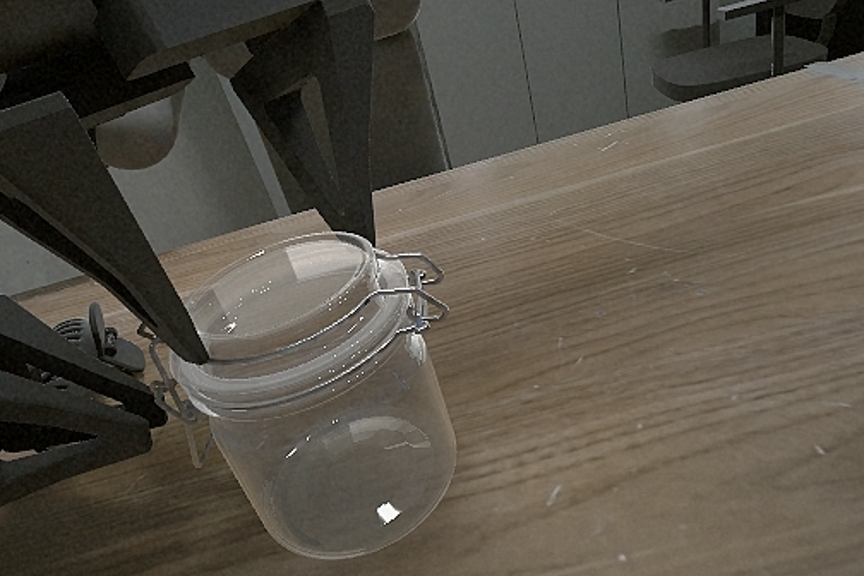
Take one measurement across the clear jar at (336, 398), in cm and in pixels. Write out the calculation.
True span ≈ 10.9 cm
Endpoints: (248, 254), (415, 527)
Apparent span = √((415 - 248)² + (527 - 254)²) = 320 px
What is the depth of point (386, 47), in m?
0.512
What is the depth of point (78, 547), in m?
0.233
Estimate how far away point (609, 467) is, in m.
0.197
